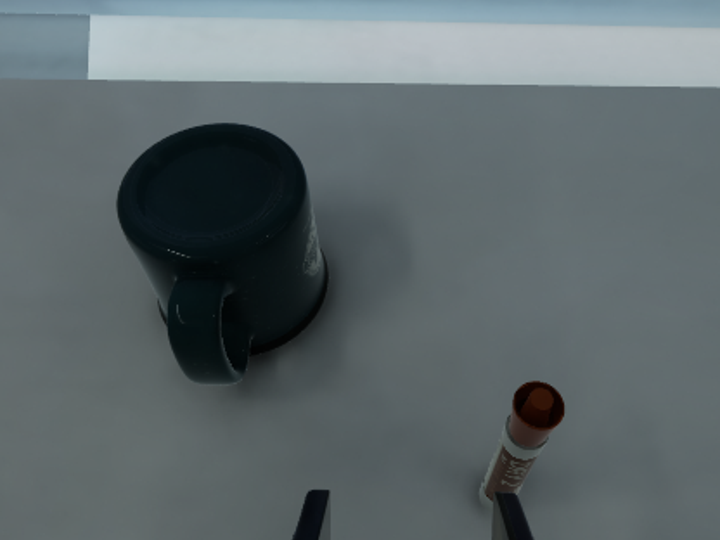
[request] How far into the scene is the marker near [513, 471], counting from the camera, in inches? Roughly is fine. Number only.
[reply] 10
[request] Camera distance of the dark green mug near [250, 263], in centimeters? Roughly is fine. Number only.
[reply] 31
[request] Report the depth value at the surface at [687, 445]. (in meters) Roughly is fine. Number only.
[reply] 0.33
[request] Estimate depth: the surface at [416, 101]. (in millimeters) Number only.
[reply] 498
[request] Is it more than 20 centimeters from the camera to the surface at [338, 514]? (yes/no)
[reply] yes
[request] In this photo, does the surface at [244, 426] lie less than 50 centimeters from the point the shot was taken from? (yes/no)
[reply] yes
